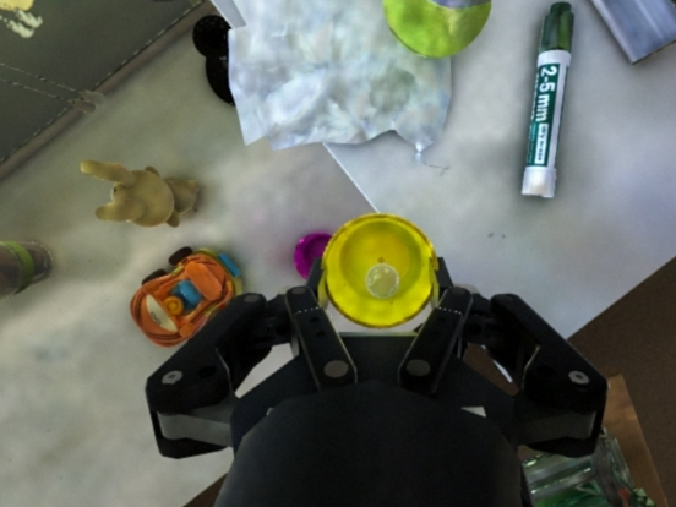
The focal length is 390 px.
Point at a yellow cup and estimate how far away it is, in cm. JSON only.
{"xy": [361, 234], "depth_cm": 22.3}
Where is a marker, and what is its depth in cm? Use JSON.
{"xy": [548, 88], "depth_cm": 24.4}
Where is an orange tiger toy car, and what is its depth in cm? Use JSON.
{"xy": [185, 314], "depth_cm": 44.6}
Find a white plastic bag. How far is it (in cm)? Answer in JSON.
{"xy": [298, 83], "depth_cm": 25.0}
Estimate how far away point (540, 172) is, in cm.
24.5
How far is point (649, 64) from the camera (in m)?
0.261
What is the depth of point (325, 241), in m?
0.476
